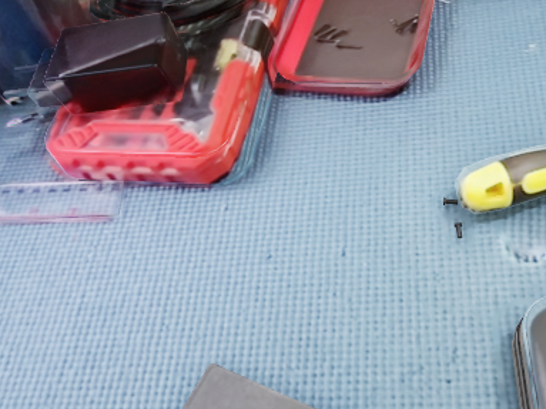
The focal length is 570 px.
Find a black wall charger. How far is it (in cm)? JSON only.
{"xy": [103, 69], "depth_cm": 29.2}
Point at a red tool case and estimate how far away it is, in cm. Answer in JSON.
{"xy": [117, 148], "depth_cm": 30.2}
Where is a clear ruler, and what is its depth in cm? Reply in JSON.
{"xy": [74, 203], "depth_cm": 31.8}
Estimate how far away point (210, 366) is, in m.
0.26
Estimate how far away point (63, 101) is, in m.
0.31
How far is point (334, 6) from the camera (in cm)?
36.4
